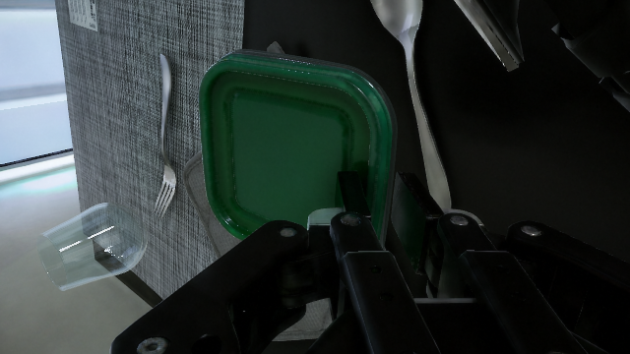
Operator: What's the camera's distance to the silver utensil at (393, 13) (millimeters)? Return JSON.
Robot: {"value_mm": 287}
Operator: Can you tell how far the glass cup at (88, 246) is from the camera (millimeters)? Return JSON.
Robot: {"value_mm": 499}
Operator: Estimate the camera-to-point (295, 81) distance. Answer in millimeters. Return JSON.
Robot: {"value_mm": 166}
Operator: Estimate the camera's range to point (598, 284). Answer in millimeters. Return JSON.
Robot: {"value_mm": 108}
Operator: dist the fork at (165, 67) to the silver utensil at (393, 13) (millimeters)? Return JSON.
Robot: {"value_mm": 252}
